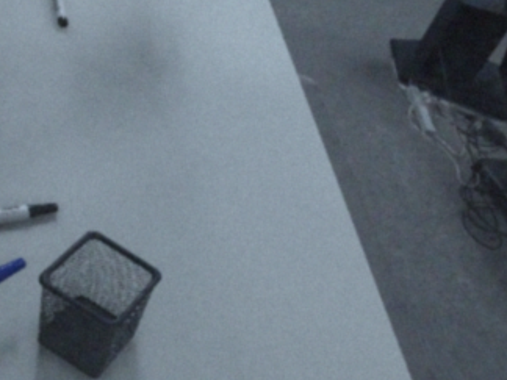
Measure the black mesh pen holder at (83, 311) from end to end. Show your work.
Actual size ≈ 11.9 cm
Edges: (54, 353), (124, 248)
Apparent size = sqrt((124 - 54)^2 + (353 - 248)^2) = 126 px
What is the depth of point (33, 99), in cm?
77.1
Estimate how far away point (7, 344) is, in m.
0.543
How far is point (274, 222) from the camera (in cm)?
75.9
